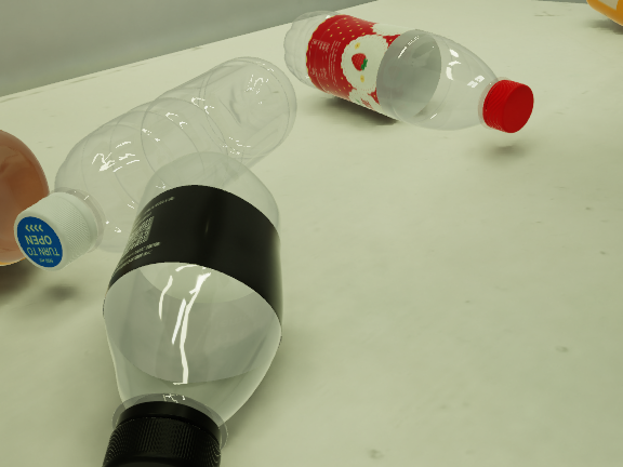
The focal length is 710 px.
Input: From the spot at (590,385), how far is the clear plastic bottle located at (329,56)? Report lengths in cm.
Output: about 35.7 cm
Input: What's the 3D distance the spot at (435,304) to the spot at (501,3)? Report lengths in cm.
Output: about 77.9 cm
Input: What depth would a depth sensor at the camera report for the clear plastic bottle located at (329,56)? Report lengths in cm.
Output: about 54.8 cm
